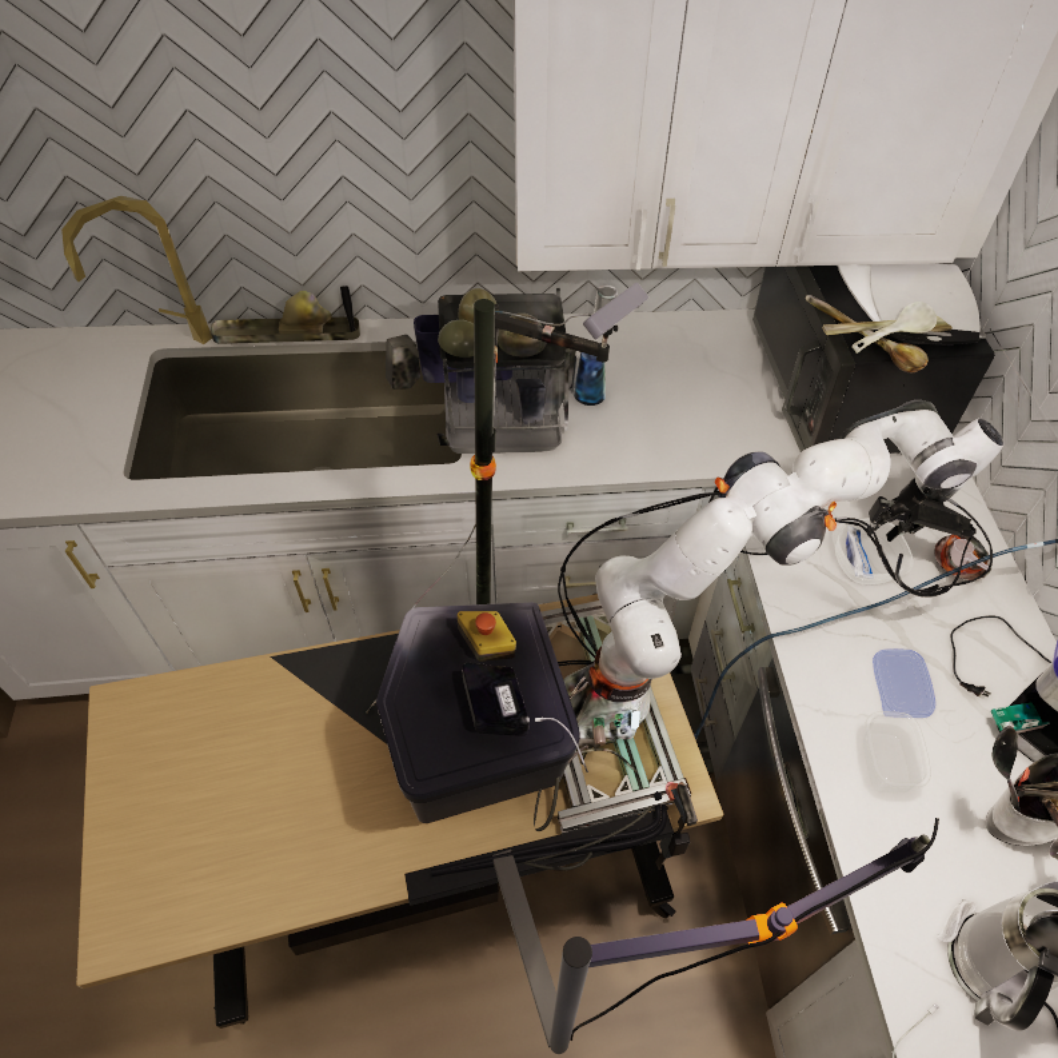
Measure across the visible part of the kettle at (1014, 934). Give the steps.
Real span: about 15.2 cm
Opposite edges: (997, 903), (1048, 993)
Span in pixels = sqrt((1048 - 997)^2 + (993 - 903)^2) = 103 px
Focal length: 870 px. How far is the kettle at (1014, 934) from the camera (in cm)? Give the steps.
Depth = focal length * real span / span in pixels = 870 * 15.2 / 103 = 128.4 cm
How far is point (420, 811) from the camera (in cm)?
167.2
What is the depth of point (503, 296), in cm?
208.3
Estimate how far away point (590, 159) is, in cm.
175.9
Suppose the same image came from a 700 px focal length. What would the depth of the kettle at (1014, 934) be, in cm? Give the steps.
Depth = focal length * real span / span in pixels = 700 * 15.2 / 103 = 103.3 cm
